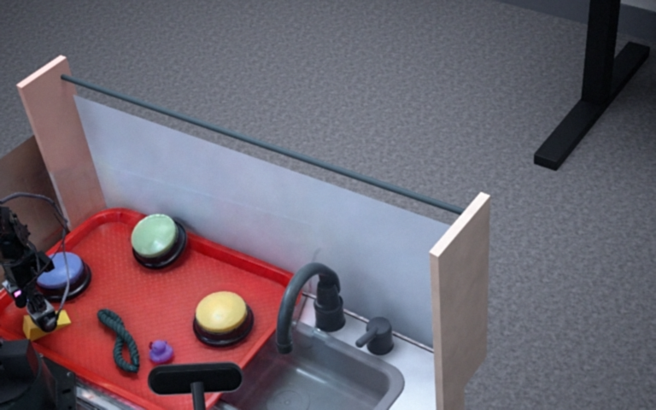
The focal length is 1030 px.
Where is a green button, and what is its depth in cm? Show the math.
Location: (161, 235)
Edge pixels: (137, 261), (177, 222)
Size in the image = √((177 − 137)² + (261 − 222)²) = 56 px
Real size ≈ 8.5 cm
Depth = focal length × real size / size in the image = 1030 × 8.5 / 56 = 156.3 cm
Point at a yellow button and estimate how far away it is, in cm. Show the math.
Location: (220, 324)
Edge pixels: (194, 319), (254, 319)
Size in the image = 254 − 194 = 60 px
Real size ≈ 8.5 cm
Depth = focal length × real size / size in the image = 1030 × 8.5 / 60 = 145.9 cm
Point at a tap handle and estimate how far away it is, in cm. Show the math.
Location: (381, 340)
Edge pixels: (369, 352), (389, 321)
Size in the image = √((389 − 369)² + (352 − 321)²) = 37 px
Real size ≈ 5.3 cm
Depth = focal length × real size / size in the image = 1030 × 5.3 / 37 = 147.5 cm
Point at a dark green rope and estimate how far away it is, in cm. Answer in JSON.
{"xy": [123, 334], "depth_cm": 145.0}
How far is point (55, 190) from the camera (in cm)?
161.1
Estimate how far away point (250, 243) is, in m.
1.536
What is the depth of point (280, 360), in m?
1.501
